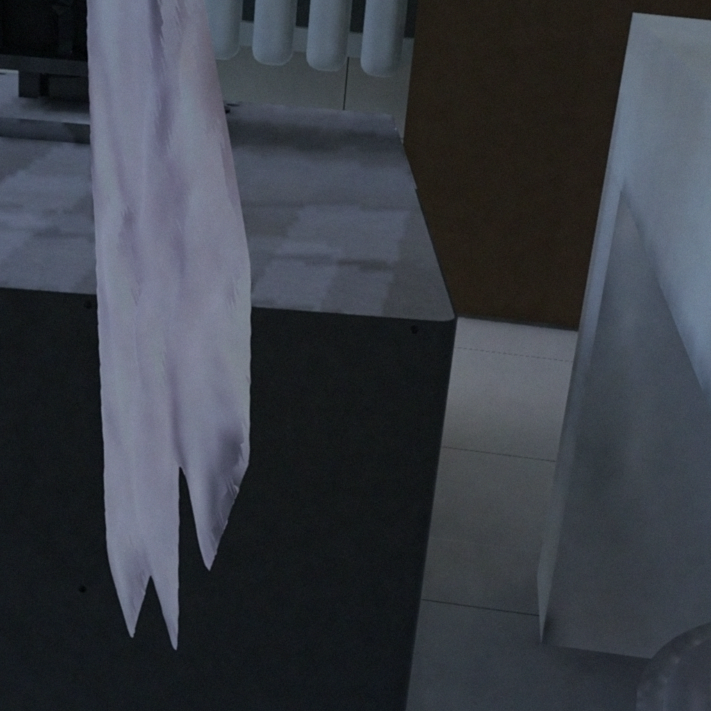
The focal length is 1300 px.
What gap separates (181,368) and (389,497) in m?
0.259

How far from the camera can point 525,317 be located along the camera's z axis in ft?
5.568

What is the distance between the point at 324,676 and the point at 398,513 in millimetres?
111

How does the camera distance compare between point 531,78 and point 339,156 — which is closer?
point 339,156

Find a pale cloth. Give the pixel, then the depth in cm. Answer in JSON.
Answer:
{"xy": [171, 404], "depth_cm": 47.2}

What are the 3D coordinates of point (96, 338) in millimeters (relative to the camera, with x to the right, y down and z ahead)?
(-131, -8, 655)

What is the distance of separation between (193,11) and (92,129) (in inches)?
3.74

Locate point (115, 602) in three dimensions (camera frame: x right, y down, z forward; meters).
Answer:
(-0.132, 0.136, 0.711)

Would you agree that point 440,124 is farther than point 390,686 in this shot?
Yes

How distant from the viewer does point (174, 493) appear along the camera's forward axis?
0.483 metres

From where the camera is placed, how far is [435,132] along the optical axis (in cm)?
162.6

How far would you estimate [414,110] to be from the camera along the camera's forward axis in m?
1.619

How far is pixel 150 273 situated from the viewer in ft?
1.537

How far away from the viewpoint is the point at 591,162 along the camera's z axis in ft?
5.312

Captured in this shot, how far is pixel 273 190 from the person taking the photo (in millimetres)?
883

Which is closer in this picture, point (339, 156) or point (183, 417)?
point (183, 417)

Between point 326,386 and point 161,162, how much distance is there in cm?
24.6

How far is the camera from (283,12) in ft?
5.494
